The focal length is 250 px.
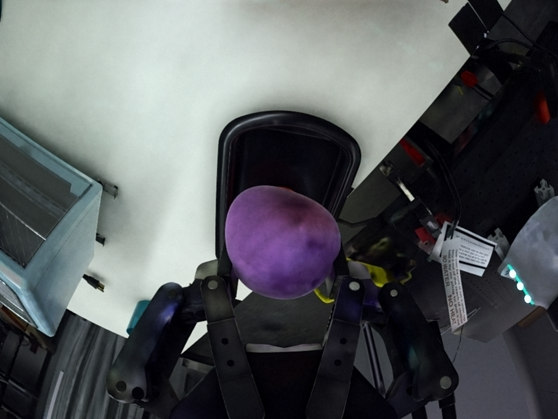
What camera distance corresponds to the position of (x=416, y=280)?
1.226 ft

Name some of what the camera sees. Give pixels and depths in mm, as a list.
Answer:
- purple plush fruit (266, 248): 106 mm
- light blue toaster oven (28, 169): 190 mm

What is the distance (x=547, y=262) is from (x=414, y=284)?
0.795 ft

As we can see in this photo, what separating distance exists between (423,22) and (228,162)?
27.0cm

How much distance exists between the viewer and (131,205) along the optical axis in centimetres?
32.4

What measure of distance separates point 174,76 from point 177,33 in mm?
49

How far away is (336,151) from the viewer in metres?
0.278

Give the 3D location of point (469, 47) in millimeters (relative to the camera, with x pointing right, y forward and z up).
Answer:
(229, 184, 194)

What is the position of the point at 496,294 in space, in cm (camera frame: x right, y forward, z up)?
(55.7, 42.4, -21.8)

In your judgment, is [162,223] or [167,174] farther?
[162,223]

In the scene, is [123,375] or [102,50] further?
[102,50]

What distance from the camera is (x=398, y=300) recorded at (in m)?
0.095

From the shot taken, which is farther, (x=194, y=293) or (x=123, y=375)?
(x=194, y=293)

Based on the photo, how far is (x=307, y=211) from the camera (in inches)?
4.39

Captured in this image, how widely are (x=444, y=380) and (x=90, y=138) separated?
1.332 ft

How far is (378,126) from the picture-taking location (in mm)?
258

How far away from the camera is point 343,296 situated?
0.098m

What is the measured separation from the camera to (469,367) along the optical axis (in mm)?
1054
